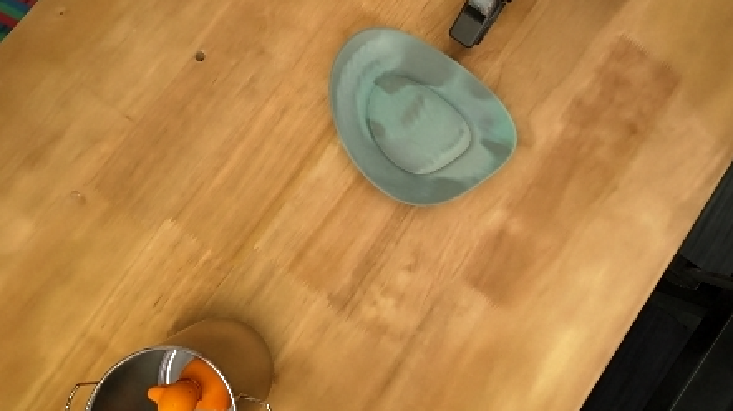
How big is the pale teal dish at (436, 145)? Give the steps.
Actual size ~ 16.2 cm
Edge pixels: (341, 47), (478, 184)
Size in pixels = sqrt((478 - 341)**2 + (184 - 47)**2) = 194 px
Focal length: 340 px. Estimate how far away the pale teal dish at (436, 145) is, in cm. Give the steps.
Distance = focal length * actual size / size in pixels = 340 * 16.2 / 194 = 28.4 cm
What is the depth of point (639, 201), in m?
0.294
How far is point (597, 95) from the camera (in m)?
0.304
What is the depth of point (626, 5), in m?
0.313
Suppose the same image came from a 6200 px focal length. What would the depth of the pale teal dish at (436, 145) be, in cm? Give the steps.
Distance = focal length * actual size / size in pixels = 6200 * 16.2 / 194 = 517.7 cm
